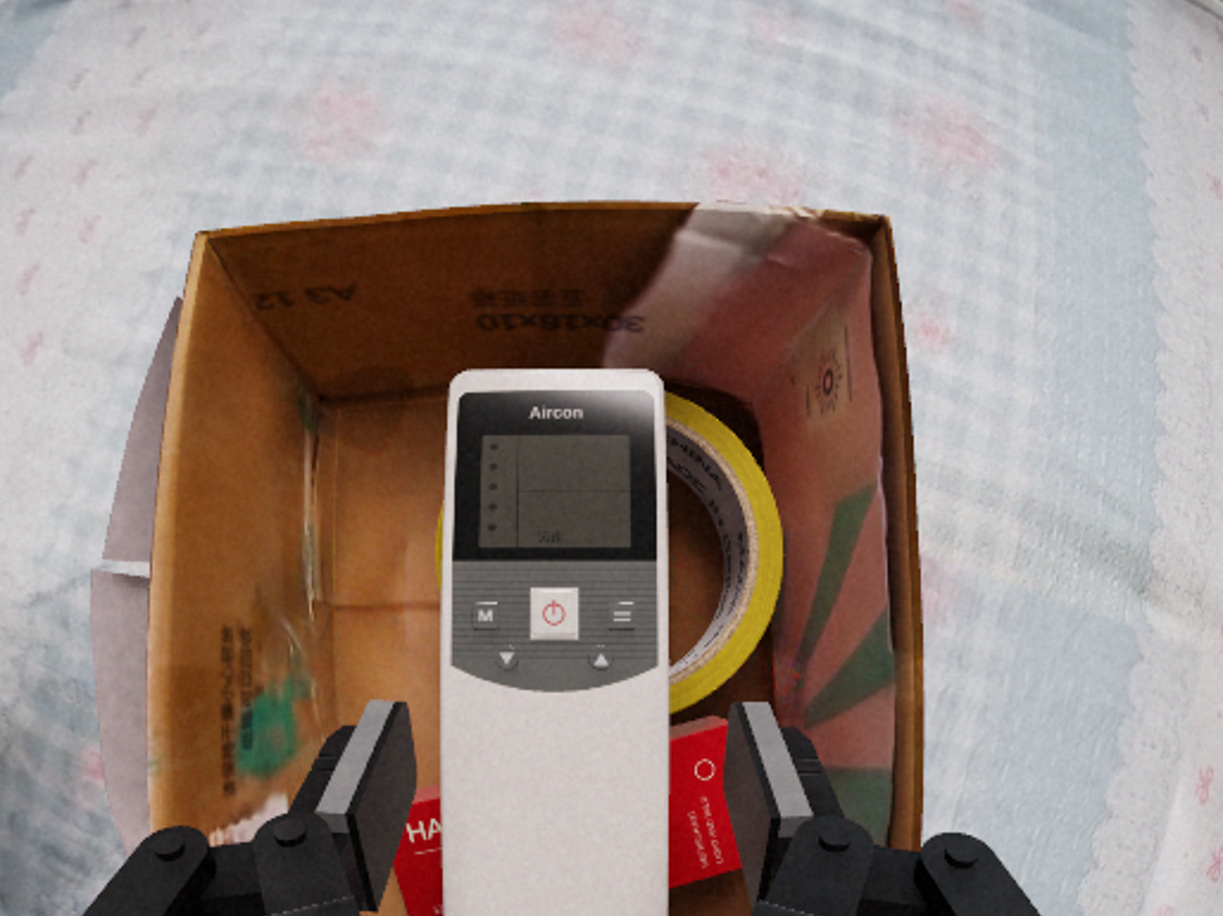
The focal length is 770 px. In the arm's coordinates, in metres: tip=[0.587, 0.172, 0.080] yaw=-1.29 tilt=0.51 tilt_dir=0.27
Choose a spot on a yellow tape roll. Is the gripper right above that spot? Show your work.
Yellow tape roll: pixel (757, 550)
Spot straight below the gripper: (572, 733)
Error right in the picture ≈ 0.049 m
Error up in the picture ≈ 0.045 m
Picture right, in the arm's axes = (cos(yaw), sin(yaw)) = (cos(-1.29), sin(-1.29)) = (0.277, -0.961)
Picture up, in the arm's axes = (-sin(yaw), cos(yaw)) = (0.961, 0.277)
Move = error right * picture right + error up * picture up = 0.049 * (0.277, -0.961) + 0.045 * (0.961, 0.277) = (0.057, -0.035) m
Target = tip + move = (0.587, 0.172) + (0.057, -0.035) = (0.644, 0.137) m
Length of the move = sqrt(0.057^2 + (-0.035)^2) = 0.067 m
Lined up (within 0.02 m)? 0.067 >= 0.02, so no
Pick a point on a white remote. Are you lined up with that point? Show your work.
White remote: pixel (560, 581)
Spot straight below the gripper: (572, 733)
Error right in the picture ≈ -0.002 m
Error up in the picture ≈ 0.035 m
Picture right, in the arm's axes = (cos(yaw), sin(yaw)) = (cos(-1.29), sin(-1.29)) = (0.277, -0.961)
Picture up, in the arm's axes = (-sin(yaw), cos(yaw)) = (0.961, 0.277)
Move = error right * picture right + error up * picture up = -0.002 * (0.277, -0.961) + 0.035 * (0.961, 0.277) = (0.033, 0.012) m
Target = tip + move = (0.587, 0.172) + (0.033, 0.012) = (0.620, 0.184) m
Length of the move = sqrt(0.033^2 + 0.012^2) = 0.035 m
Lined up (within 0.02 m)? 0.035 >= 0.02, so no
